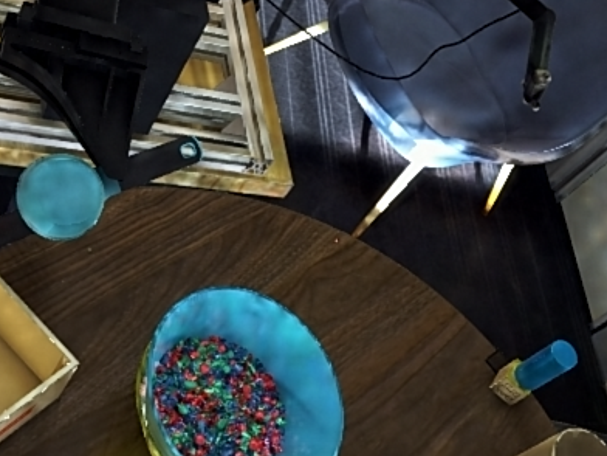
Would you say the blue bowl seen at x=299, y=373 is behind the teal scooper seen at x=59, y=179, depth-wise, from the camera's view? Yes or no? yes
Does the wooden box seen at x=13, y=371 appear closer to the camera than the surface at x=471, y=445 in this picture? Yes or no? yes
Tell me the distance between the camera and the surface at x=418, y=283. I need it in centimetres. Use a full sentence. The camera is separated from the surface at x=418, y=283 by 99.4 cm.
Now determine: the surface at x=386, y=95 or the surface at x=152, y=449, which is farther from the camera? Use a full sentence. Looking at the surface at x=386, y=95 and the surface at x=152, y=449, the one further back is the surface at x=386, y=95.
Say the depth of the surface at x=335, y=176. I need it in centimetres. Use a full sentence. The surface at x=335, y=176 is at a depth of 258.3 cm.
